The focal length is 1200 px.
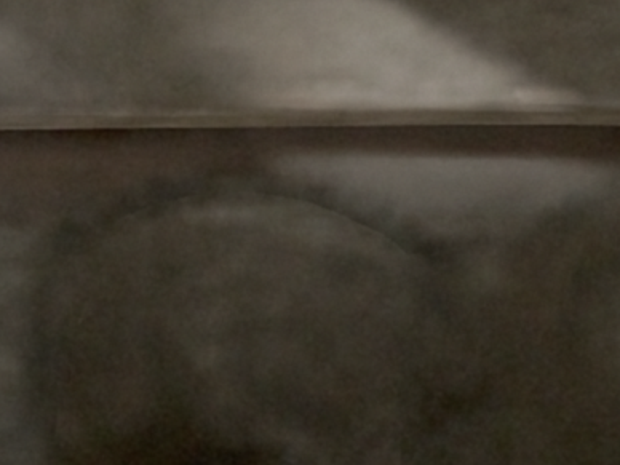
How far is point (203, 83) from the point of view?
0.412 ft

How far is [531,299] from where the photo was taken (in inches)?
5.08

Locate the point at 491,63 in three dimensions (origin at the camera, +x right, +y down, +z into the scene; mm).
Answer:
(19, -18, 125)

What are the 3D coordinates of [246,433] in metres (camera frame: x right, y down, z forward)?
(-0.007, 0.024, 0.144)

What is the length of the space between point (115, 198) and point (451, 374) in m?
0.040

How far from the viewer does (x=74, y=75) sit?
0.126 meters

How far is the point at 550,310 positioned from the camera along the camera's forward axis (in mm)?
132

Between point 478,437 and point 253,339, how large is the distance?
2.9 centimetres

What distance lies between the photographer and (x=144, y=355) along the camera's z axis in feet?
0.449

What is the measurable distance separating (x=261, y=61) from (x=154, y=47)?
0.011 metres

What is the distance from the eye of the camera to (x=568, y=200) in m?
0.127

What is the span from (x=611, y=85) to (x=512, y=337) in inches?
1.13

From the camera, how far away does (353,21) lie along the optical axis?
0.411ft

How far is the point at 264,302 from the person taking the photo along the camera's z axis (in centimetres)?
13.7

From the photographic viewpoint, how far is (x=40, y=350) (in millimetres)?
128

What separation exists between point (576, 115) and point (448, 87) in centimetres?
1.4

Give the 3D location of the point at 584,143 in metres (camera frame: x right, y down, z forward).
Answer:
(0.031, -0.010, 0.133)
